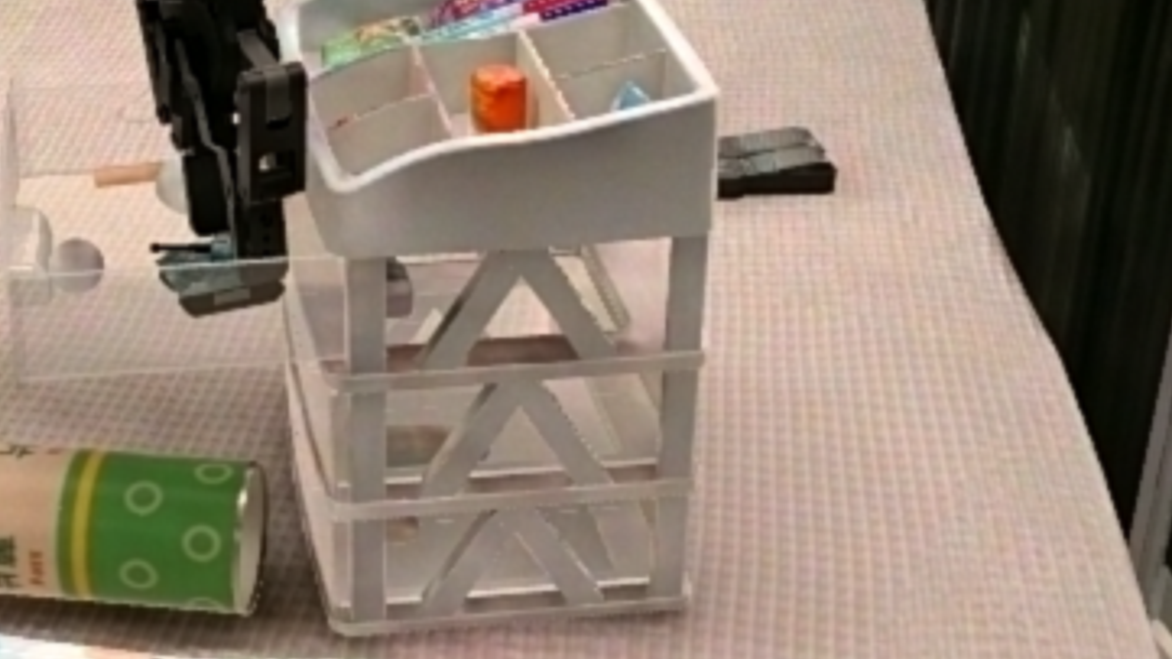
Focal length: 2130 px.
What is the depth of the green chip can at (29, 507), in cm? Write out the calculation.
Physical size ≈ 6.4 cm
Edges: (22, 593), (35, 444)
Size in the image = √((35 - 22)² + (593 - 444)²) = 150 px
Distance from the camera = focal length × physical size / size in the image = 2130 × 6.4 / 150 = 90.9 cm
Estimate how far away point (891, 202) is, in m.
1.29
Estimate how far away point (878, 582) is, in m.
0.95
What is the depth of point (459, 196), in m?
0.83
